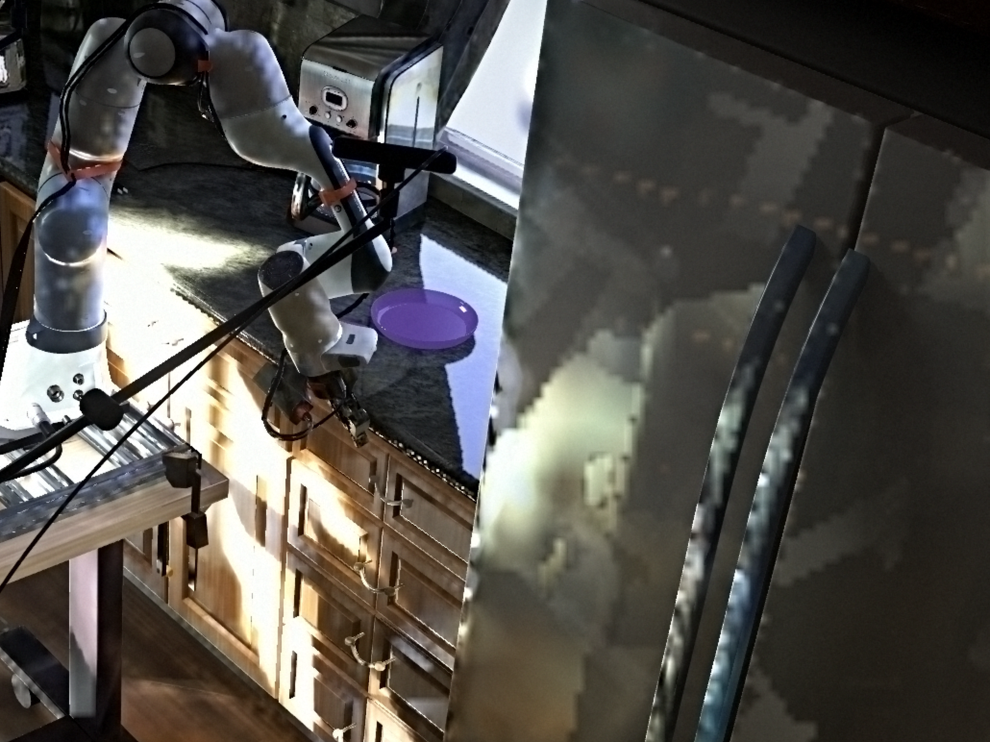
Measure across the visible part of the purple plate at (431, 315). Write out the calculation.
True size ≈ 18.3 cm
Edges: (372, 318), (478, 318)
Apparent size = 478 − 372 = 106 px
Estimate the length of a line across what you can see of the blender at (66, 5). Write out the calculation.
True size ≈ 14.0 cm
Edges: (41, 5), (102, 7)
Apparent size = √((102 − 41)² + (7 − 5)²) = 61 px
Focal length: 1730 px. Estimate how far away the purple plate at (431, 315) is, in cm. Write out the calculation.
Depth = focal length × true size / apparent size = 1730 × 18.3 / 106 = 298.7 cm
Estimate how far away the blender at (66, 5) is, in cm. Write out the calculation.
Depth = focal length × true size / apparent size = 1730 × 14.0 / 61 = 397.0 cm
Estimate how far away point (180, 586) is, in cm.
340.9
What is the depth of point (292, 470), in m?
2.974
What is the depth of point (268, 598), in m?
3.166
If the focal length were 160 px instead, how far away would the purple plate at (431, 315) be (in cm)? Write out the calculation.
Depth = focal length × true size / apparent size = 160 × 18.3 / 106 = 27.6 cm
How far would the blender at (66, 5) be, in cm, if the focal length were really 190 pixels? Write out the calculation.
Depth = focal length × true size / apparent size = 190 × 14.0 / 61 = 43.6 cm
